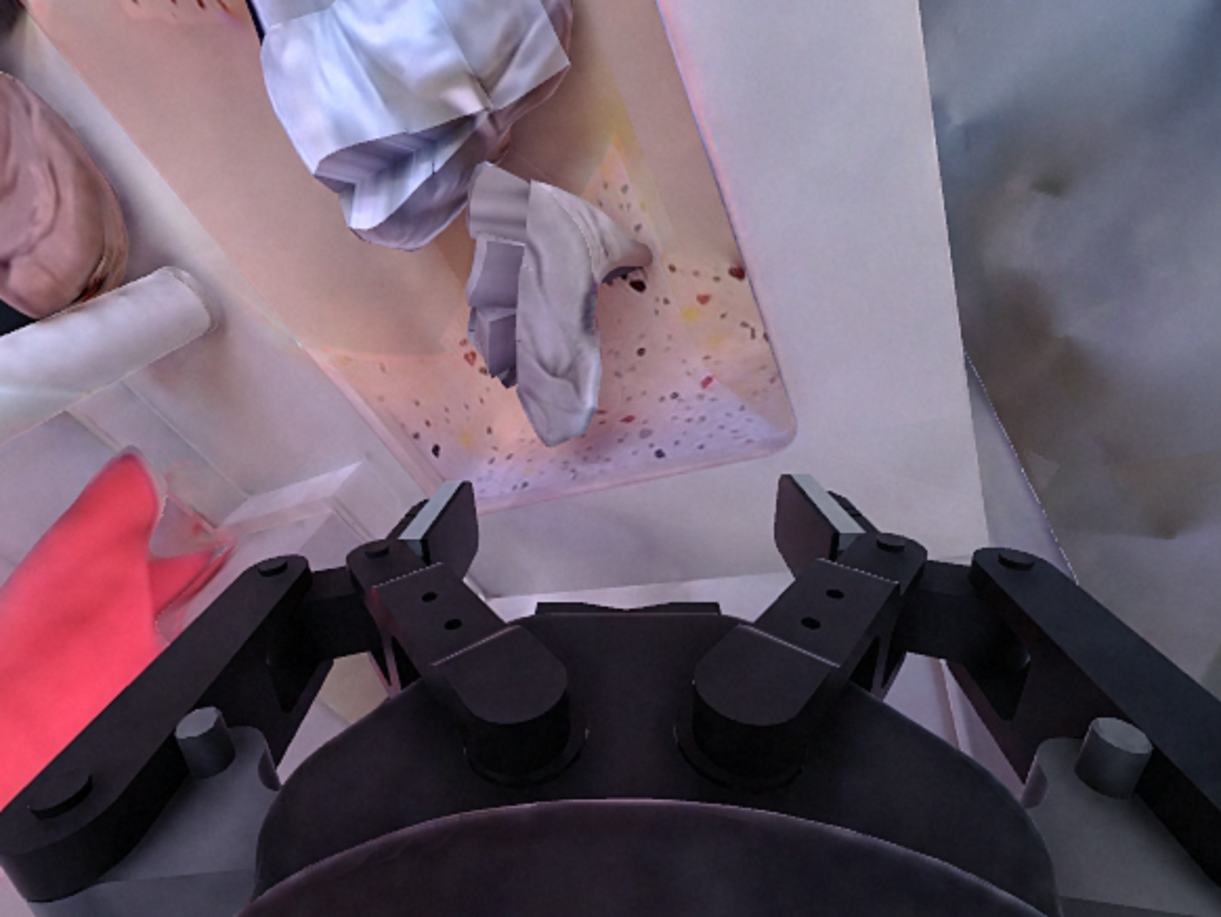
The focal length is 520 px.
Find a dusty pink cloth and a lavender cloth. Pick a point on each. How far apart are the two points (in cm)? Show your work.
Dusty pink cloth: at (55, 231), depth ~ 30.6 cm
Lavender cloth: at (512, 275), depth ~ 34.1 cm
Gap across the image ~ 26.3 cm
Depth gap = 34.1 - 30.6 = 3.5 cm
Distance = sqrt(gap across the image**2 + depth gap**2) = sqrt(26.3**2 + 3.5**2) = 26.5 cm
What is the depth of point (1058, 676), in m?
0.072
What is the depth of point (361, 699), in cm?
39.8
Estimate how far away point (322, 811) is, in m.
0.056
